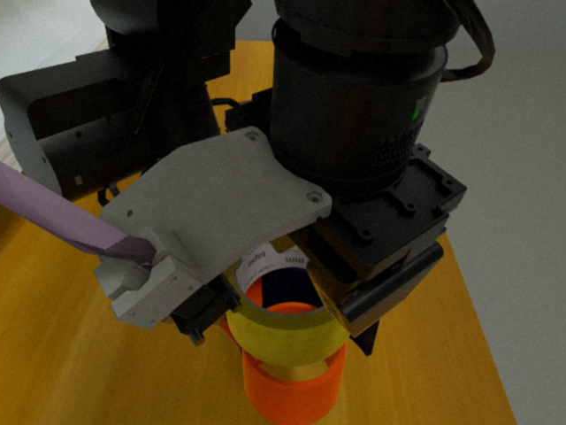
> Tell which is farther away: pixel (68, 92) or pixel (217, 178).
A: pixel (217, 178)
B: pixel (68, 92)
B
> Give me the depth of pixel (408, 92).
A: 18.2cm
B: 11.6cm
B
> From this vantage point, how far off is pixel (198, 212)?
A: 13.6cm
B: 28.9cm
A
